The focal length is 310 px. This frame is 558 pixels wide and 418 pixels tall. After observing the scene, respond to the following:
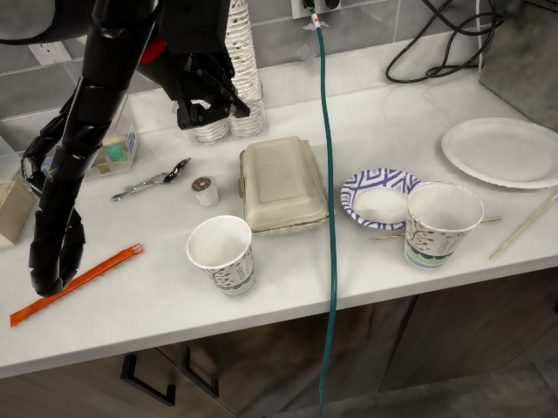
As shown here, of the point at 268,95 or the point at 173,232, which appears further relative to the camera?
the point at 268,95

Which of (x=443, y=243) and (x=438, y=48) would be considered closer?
(x=443, y=243)

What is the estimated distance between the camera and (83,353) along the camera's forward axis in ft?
1.510

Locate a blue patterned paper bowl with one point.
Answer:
(372,208)

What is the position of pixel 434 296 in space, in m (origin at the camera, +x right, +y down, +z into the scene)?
(0.276, 0.155, 0.547)

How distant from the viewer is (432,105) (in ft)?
2.527

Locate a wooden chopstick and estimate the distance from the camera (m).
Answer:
(555, 196), 0.525 m

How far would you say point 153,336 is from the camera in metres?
0.455

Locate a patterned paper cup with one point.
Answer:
(438,223)

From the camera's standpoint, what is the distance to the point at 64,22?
112mm

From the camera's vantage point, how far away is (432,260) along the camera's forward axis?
43.8 centimetres

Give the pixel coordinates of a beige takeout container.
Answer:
(282, 205)

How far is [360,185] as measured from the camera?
582mm

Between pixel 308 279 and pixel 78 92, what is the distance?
0.438 metres

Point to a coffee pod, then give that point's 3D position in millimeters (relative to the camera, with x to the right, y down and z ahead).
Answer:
(207, 196), at (-139, -25, 605)

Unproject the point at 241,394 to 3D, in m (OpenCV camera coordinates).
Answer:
(-0.099, 0.487, 0.808)

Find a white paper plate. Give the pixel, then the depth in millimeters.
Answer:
(532, 166), 582 millimeters

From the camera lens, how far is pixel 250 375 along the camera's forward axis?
0.709 metres

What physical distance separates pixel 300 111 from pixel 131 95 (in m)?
0.438

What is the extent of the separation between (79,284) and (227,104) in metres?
0.411

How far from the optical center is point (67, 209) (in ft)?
0.390

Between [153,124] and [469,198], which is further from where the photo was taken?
[153,124]

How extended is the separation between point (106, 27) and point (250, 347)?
1.996ft
